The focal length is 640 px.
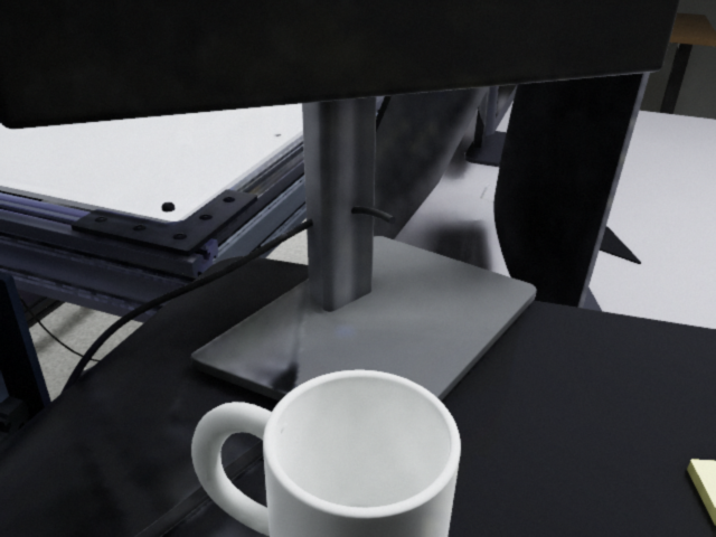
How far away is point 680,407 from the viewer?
43.0 cm

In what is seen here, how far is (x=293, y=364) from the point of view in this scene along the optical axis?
43.7 centimetres

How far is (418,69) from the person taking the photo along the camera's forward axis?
0.39 m

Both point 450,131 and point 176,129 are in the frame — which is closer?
point 176,129

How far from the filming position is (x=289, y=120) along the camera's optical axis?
90.5 centimetres

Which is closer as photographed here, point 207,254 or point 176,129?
point 207,254

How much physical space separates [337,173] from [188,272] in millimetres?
214

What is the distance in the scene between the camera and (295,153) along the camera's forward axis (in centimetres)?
83.7

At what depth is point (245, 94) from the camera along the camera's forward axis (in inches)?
14.20

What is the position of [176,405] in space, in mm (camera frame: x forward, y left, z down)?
(420, 120, 91)

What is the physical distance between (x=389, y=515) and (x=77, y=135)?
2.470 feet

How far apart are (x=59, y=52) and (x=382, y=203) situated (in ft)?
1.59

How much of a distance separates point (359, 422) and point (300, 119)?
0.67 m

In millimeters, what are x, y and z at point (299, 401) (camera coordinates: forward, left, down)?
(287, 27, 60)

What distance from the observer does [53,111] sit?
328 millimetres

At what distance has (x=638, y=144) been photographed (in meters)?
1.59

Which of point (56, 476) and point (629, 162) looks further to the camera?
point (629, 162)
